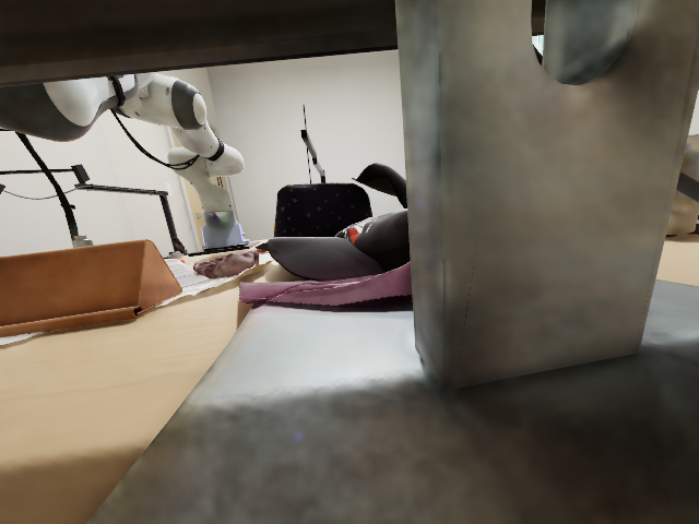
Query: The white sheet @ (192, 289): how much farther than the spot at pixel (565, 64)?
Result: ~18.5cm
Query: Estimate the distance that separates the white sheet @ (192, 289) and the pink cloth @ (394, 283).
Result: ~23.9cm
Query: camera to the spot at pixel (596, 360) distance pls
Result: ~7.2cm
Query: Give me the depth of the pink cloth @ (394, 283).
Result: ~13.6cm
